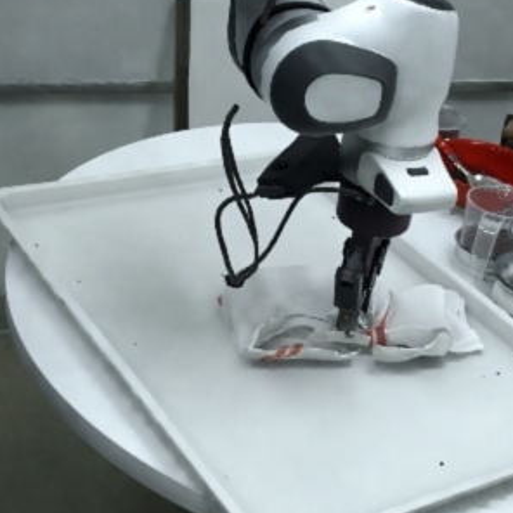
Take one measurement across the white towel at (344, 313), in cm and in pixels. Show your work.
Physical size ~ 28.2 cm
Edge pixels: (218, 311), (464, 315)
Apparent size = sqrt((464 - 218)**2 + (315 - 311)**2) = 246 px
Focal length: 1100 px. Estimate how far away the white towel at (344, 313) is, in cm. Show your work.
Distance from the camera = focal length * physical size / apparent size = 1100 * 28.2 / 246 = 126.1 cm
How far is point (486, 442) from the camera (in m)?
1.064
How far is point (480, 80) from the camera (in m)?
2.362
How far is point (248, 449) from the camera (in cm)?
100.5
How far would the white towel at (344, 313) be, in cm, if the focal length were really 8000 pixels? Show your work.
Distance from the camera = focal length * physical size / apparent size = 8000 * 28.2 / 246 = 917.1 cm
